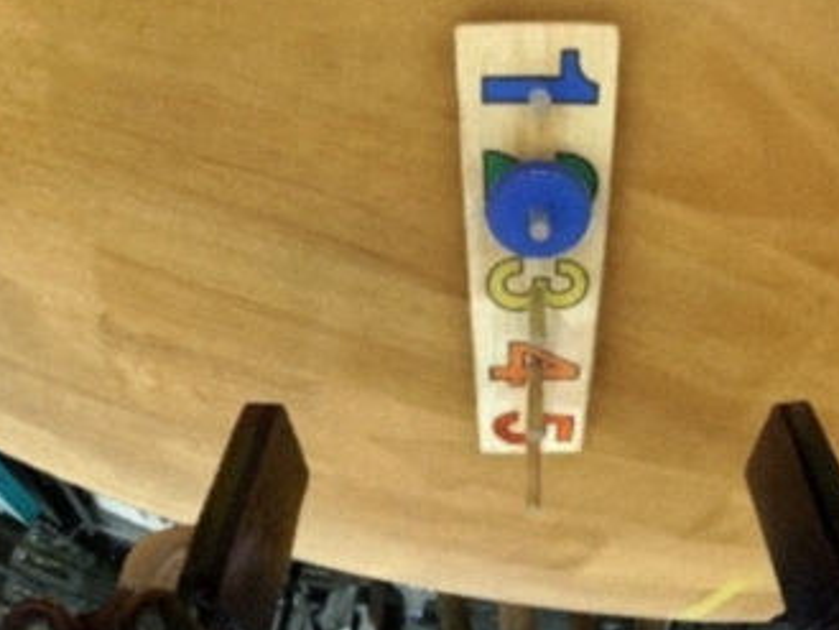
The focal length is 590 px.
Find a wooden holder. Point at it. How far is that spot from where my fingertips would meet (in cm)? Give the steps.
Where the fingertips would meet: pixel (528, 392), depth ≈ 11.2 cm
Wooden holder: pixel (524, 103), depth ≈ 19.0 cm
Ahead = object depth − fingertip depth = 19.0 − 11.2 = 7.8 cm
Right of the fingertips ≈ 0.2 cm
Down from the fingertips ≈ -8.6 cm
Straight-line distance = √(ahead² + right² + down²) = √(7.8² + 0.2² + (-8.6)²) = 11.6 cm
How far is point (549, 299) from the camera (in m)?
0.242
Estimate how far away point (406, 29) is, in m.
0.184
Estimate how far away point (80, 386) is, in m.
0.304
